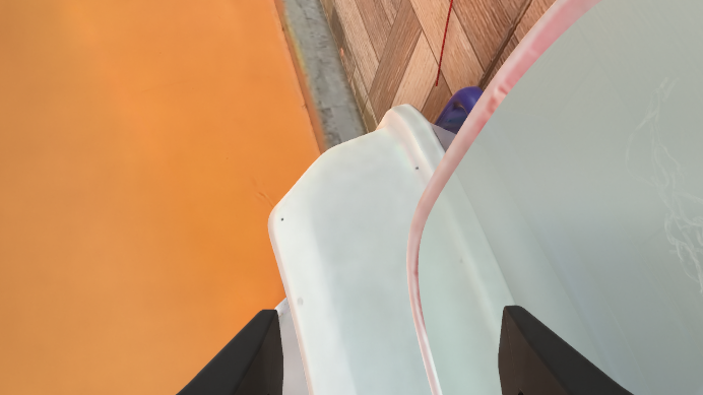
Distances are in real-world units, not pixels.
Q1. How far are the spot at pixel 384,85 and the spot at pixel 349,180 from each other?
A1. around 13.6 in

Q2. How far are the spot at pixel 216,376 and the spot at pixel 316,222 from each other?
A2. around 9.9 in

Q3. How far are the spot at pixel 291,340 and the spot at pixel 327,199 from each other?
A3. around 9.8 in

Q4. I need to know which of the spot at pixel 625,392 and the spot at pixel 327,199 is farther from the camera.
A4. the spot at pixel 327,199

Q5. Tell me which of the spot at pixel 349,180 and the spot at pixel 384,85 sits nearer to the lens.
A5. the spot at pixel 349,180

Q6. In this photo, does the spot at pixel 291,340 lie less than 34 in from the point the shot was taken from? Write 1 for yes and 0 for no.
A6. 1

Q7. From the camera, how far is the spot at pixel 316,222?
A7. around 13.2 in

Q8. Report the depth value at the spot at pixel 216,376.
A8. around 3.4 in

